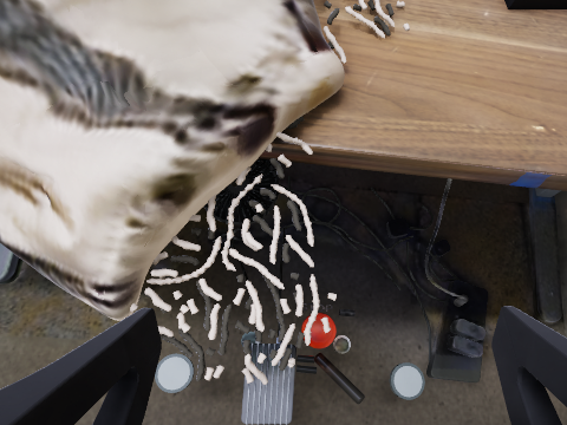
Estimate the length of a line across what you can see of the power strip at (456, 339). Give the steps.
True span: about 24.7 cm
Opposite edges: (452, 380), (463, 282)
Span in pixels = sqrt((463 - 452)^2 + (380 - 282)^2) = 99 px
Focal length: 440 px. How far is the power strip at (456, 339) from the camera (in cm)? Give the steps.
Distance from the camera = focal length * true span / span in pixels = 440 * 24.7 / 99 = 109.8 cm
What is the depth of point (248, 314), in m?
1.084
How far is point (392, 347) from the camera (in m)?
1.103
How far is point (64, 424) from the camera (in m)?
0.076
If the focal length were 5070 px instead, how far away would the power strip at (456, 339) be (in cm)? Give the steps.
Distance from the camera = focal length * true span / span in pixels = 5070 * 24.7 / 99 = 1264.9 cm
